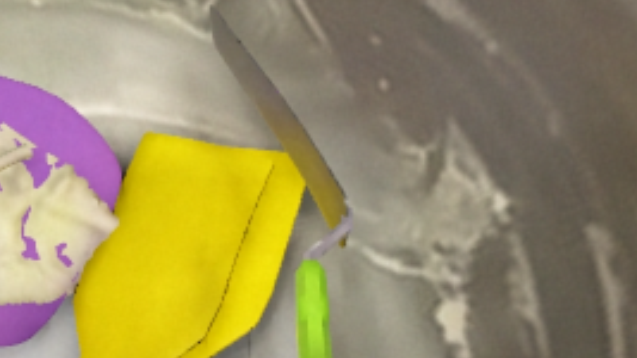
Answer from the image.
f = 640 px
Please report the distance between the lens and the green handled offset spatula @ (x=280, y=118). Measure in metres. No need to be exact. 0.17
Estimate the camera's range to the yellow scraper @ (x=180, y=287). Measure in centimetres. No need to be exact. 21
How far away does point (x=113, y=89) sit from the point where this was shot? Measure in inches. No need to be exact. 10
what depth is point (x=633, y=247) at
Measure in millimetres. 152
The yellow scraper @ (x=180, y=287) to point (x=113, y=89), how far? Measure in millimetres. 90
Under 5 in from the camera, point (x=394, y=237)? No
